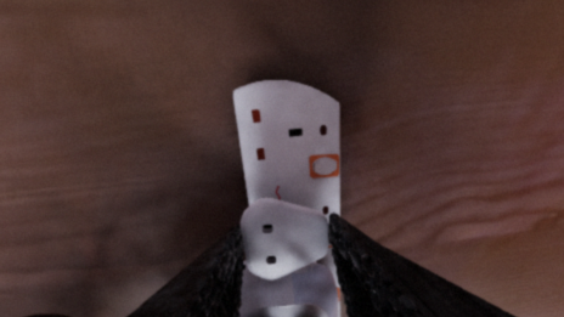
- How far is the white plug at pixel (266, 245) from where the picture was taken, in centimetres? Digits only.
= 9.3
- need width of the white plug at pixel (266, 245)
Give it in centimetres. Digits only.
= 4.4
